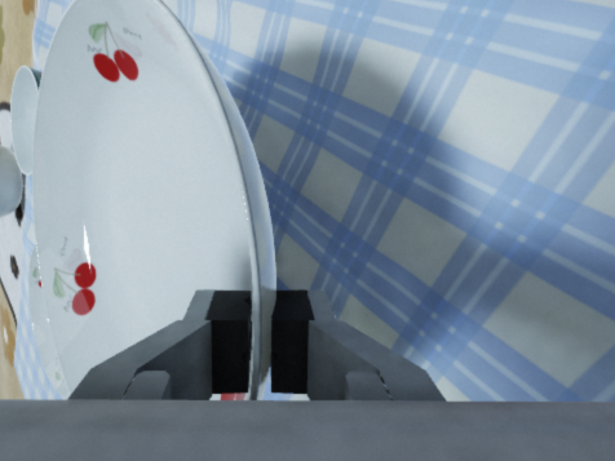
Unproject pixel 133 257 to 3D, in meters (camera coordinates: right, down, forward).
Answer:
(-0.091, 0.012, 0.160)

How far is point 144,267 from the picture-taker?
155mm

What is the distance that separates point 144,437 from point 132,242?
14.5cm

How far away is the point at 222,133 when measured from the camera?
99 mm

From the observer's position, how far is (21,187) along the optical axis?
481mm

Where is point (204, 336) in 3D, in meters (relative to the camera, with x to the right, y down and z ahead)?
(-0.023, 0.021, 0.071)

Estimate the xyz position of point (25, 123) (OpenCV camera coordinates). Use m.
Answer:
(-0.343, -0.129, 0.331)

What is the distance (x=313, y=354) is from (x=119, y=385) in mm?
39

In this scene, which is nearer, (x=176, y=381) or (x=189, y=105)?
(x=176, y=381)

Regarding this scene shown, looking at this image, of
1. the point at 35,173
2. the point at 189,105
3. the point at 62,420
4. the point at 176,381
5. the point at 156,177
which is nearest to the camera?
the point at 62,420

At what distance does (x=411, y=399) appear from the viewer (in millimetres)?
55

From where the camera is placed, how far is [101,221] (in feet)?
0.578

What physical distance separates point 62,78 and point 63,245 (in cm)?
9.9

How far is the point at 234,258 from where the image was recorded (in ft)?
0.362

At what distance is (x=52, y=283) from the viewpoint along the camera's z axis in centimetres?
18.0

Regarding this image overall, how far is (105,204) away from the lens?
0.172 meters

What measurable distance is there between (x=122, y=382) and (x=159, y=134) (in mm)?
106

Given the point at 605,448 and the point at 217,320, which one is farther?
the point at 217,320

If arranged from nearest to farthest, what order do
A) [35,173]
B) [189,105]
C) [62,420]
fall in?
[62,420] → [189,105] → [35,173]

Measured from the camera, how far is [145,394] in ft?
0.165

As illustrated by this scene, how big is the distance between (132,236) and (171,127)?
0.220ft

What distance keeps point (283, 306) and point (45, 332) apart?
1.728 ft

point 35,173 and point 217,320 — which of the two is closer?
point 217,320
